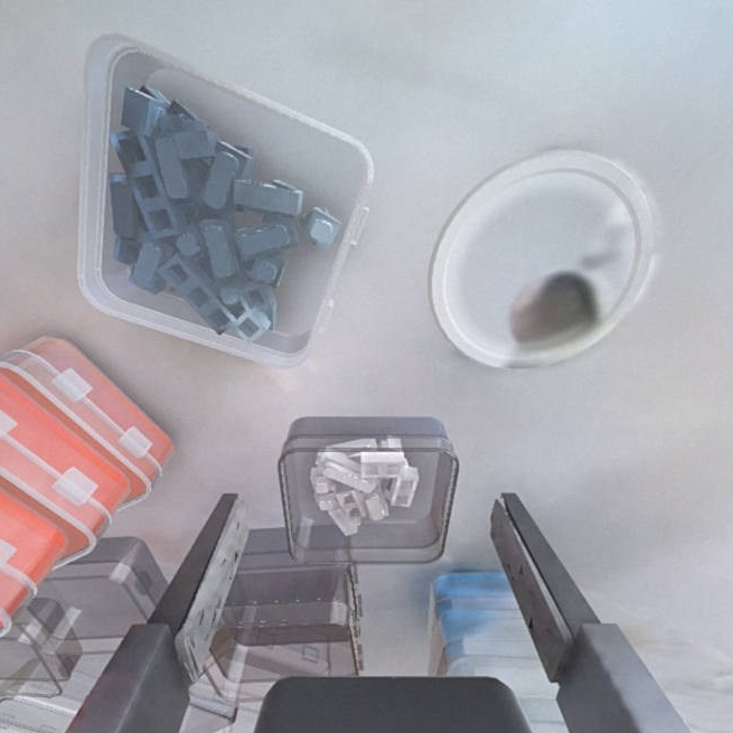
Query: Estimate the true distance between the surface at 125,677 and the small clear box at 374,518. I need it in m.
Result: Roughly 0.07 metres in a straight line.
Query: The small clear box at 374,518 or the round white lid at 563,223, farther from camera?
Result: The small clear box is more distant.
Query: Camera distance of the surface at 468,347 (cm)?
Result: Looks like 11 centimetres.
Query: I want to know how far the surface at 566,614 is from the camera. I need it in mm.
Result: Its depth is about 79 millimetres.
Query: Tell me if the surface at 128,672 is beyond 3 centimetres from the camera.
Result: Yep
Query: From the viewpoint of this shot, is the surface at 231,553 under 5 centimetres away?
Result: Nope
